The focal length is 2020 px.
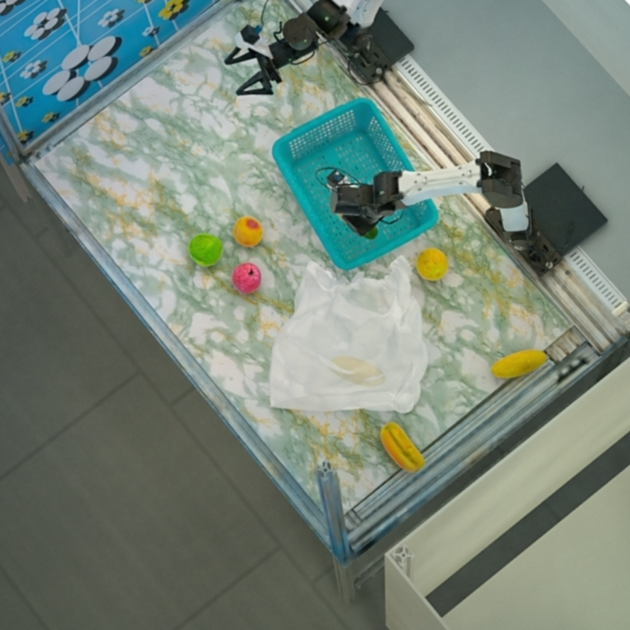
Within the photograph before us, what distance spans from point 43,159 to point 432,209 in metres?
0.922

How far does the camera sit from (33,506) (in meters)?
5.249

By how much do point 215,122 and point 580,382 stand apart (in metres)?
1.261

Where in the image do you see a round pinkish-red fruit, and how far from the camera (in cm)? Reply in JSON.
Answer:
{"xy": [245, 277], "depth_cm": 452.9}

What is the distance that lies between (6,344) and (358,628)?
3.942 ft

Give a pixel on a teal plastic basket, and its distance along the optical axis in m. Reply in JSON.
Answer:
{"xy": [320, 224], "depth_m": 4.574}

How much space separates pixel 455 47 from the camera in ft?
15.533

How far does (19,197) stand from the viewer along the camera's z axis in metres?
5.482

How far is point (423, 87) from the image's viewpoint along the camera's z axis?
4.710m

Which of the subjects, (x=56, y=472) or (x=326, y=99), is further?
(x=56, y=472)

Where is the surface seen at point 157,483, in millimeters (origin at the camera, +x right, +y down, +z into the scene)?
(-409, 440, 5254)

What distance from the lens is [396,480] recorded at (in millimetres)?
4479

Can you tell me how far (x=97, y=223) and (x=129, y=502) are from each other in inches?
36.02

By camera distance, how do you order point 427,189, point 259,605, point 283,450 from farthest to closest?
point 259,605, point 283,450, point 427,189

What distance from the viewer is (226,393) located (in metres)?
4.530

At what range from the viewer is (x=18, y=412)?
531.8 centimetres

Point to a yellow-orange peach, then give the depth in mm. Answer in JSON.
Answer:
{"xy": [248, 235], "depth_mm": 4566}

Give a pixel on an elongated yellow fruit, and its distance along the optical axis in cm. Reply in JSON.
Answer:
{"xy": [523, 361], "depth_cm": 447.4}

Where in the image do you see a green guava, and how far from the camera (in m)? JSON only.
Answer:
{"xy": [211, 249], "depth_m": 4.552}

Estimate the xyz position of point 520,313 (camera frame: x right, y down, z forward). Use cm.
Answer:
(46.4, -0.4, 455.6)

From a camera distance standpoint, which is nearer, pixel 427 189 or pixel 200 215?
pixel 427 189

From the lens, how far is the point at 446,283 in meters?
4.581

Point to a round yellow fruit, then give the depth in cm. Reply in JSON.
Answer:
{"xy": [433, 268], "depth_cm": 452.3}
